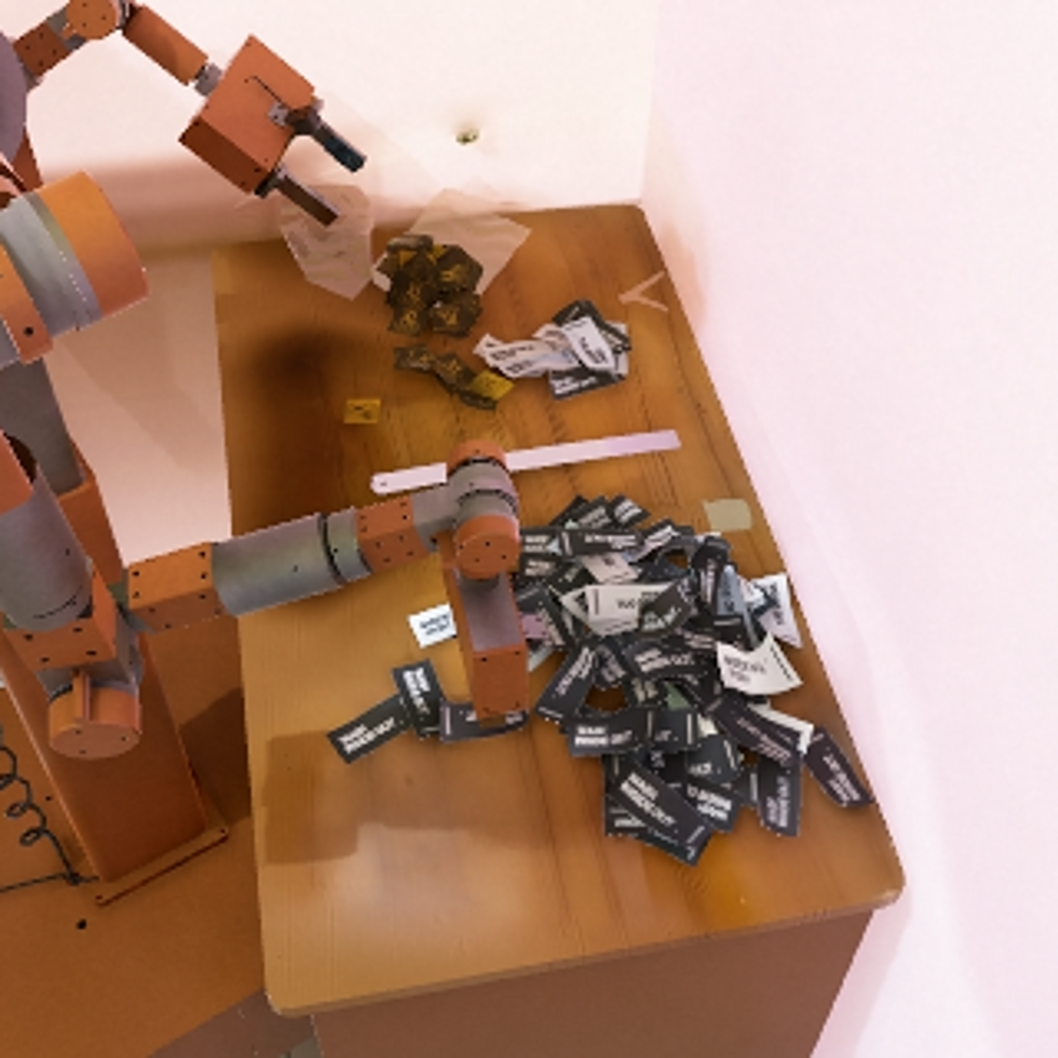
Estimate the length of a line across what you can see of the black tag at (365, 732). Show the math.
Physical size ≈ 7.5 cm
Endpoints: (335, 750), (406, 709)
Size in pixels = √((406 - 335)² + (750 - 709)²) = 82 px
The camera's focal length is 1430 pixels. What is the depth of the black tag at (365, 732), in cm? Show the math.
Depth = focal length · physical size / size in pixels = 1430 · 7.5 / 82 = 130.8 cm
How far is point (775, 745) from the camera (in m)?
1.302
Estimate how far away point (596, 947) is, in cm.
118.1
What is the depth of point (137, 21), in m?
1.412
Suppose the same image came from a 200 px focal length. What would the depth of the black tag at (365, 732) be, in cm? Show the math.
Depth = focal length · physical size / size in pixels = 200 · 7.5 / 82 = 18.3 cm
